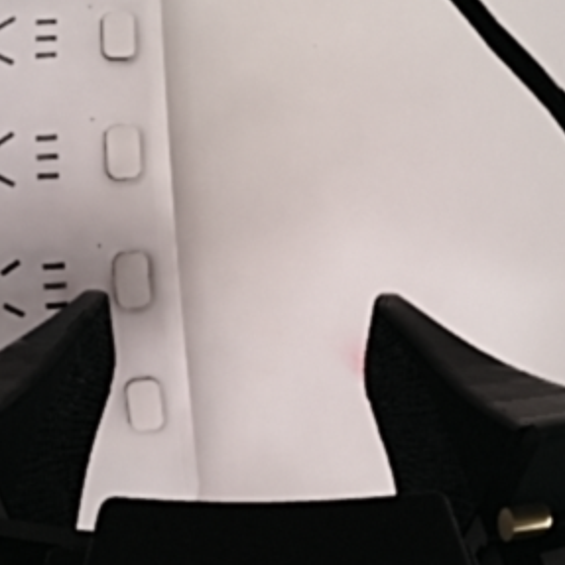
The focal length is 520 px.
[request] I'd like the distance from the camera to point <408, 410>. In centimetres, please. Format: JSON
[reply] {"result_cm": 9.7}
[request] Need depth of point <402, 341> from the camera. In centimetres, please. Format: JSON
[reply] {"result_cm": 9.9}
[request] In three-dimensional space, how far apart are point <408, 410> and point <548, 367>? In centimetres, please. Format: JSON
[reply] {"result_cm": 22.2}
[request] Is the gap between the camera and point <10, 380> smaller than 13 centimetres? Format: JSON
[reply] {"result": true}
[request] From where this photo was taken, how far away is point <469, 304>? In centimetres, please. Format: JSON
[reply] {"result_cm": 25.0}
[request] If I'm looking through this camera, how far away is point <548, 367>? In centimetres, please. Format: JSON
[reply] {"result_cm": 27.6}
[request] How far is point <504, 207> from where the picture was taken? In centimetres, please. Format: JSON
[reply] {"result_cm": 25.8}
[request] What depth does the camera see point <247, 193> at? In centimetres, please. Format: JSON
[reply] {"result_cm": 20.6}
